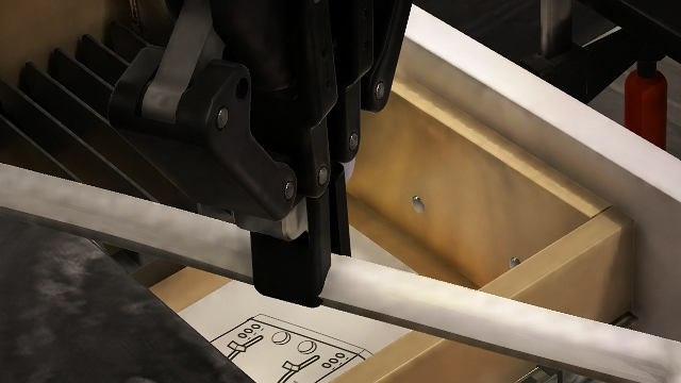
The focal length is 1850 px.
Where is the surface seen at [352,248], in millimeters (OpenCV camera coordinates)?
(6, 26, 834)

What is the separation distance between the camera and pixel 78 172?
2.877ft

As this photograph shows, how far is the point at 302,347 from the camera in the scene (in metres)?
0.787

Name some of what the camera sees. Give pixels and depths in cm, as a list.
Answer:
- white wrapped stick (527, 334): 48.3 cm

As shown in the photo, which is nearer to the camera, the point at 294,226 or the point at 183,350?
the point at 294,226

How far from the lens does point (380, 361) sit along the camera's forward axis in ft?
2.179

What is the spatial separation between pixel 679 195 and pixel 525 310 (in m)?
0.217

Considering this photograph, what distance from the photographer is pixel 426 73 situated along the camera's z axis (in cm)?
78.8

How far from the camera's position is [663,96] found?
1016 millimetres

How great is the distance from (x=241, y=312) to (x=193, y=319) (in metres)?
0.021

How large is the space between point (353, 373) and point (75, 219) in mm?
158

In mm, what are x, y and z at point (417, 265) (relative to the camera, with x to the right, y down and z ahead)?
(34, 33, 824)

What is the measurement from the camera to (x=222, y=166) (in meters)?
0.432

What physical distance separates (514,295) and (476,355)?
2.7 centimetres

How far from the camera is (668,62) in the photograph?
214.7cm

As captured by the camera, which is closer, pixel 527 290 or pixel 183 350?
pixel 183 350

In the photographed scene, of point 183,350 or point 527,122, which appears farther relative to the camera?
point 527,122

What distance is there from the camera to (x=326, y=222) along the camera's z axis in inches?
19.60
